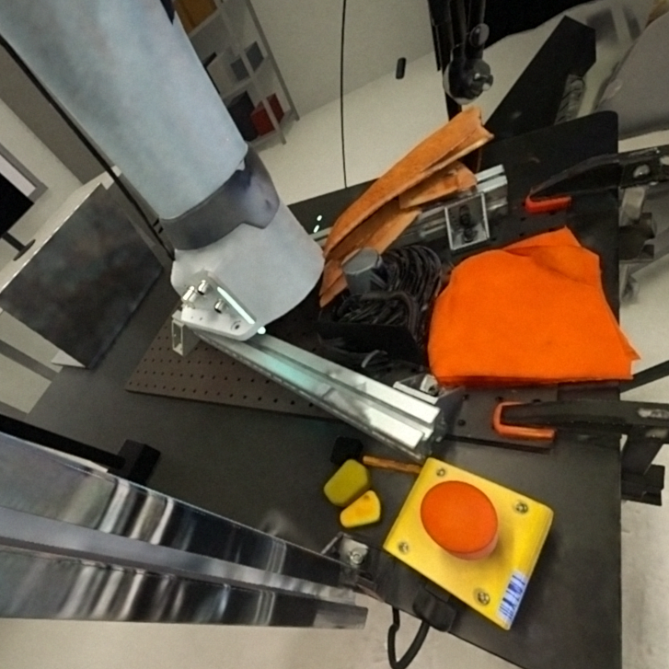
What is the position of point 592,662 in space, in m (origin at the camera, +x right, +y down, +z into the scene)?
(0.146, 0.194, 0.191)

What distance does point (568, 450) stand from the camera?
273 millimetres

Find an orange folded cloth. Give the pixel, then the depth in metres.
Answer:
[509,320], 0.332 metres

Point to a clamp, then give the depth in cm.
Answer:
(533, 421), 26.3 cm

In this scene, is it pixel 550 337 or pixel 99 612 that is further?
pixel 550 337

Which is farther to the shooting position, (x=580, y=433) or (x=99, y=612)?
(x=580, y=433)

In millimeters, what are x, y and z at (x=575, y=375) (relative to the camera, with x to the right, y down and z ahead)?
(175, 41, 286)

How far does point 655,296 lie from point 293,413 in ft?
4.022

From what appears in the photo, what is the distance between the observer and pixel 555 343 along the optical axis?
309 millimetres

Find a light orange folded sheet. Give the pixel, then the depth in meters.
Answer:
(417, 180), 0.430 meters

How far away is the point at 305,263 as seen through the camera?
40.2 centimetres

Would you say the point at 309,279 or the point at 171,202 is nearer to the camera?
the point at 171,202

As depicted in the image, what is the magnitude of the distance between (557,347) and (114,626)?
1.602 meters

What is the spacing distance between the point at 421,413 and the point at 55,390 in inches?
32.34

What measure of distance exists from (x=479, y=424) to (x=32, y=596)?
0.299 m

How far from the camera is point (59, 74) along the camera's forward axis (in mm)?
236

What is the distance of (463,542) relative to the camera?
0.550 feet

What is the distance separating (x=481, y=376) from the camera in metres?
0.307

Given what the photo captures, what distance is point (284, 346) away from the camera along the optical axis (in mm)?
391

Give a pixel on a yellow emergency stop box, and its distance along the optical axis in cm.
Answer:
(477, 537), 16.8 cm

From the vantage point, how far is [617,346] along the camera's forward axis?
0.300 metres
